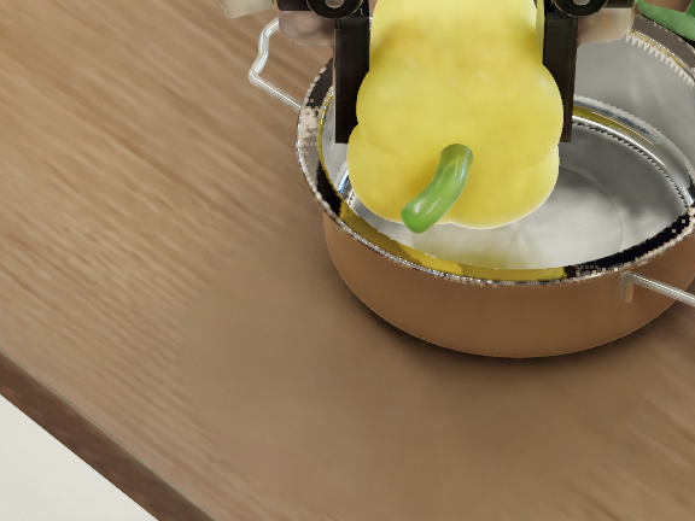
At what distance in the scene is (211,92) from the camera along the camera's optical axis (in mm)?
871

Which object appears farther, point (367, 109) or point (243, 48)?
point (243, 48)

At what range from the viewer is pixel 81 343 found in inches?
31.88

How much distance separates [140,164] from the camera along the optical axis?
0.853 metres

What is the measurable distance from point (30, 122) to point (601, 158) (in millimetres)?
136

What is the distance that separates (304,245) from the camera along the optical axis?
831 millimetres

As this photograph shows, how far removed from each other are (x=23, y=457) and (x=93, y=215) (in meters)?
0.937

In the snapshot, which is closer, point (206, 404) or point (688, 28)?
point (206, 404)

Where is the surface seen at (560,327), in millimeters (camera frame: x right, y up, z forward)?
(46, -15, 792)

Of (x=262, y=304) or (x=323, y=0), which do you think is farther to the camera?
(x=262, y=304)

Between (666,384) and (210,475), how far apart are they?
103 millimetres

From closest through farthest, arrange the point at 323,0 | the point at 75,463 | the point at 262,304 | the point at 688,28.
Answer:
the point at 323,0
the point at 262,304
the point at 688,28
the point at 75,463

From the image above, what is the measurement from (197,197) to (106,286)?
0.036m

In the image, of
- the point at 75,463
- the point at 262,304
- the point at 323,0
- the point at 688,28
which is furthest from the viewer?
the point at 75,463

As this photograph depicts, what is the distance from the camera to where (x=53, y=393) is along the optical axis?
0.799m

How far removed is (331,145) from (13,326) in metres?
0.083

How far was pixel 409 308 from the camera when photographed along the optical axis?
0.798 metres

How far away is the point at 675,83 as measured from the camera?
0.833 m

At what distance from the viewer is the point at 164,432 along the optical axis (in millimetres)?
789

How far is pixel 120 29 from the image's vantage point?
889 mm

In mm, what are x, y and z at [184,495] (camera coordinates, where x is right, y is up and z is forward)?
(-35, -50, 775)

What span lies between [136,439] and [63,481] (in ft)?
3.193

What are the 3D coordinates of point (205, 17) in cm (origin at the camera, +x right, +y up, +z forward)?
(-3.5, 6.0, 89.2)
